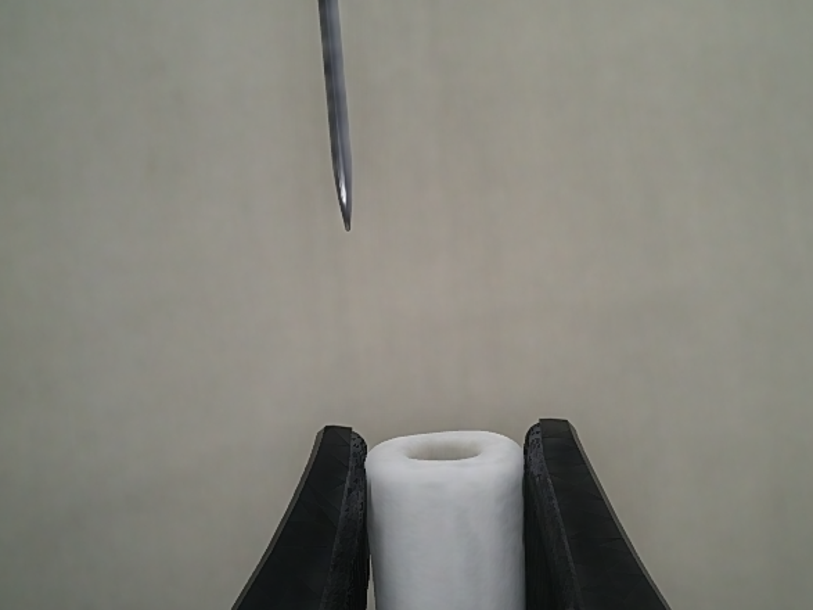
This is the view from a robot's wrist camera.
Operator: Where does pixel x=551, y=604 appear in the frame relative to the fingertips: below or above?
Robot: Below.
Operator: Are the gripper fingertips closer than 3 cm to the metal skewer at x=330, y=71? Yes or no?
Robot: No.
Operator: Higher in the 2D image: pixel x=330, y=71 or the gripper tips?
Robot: Pixel x=330, y=71.
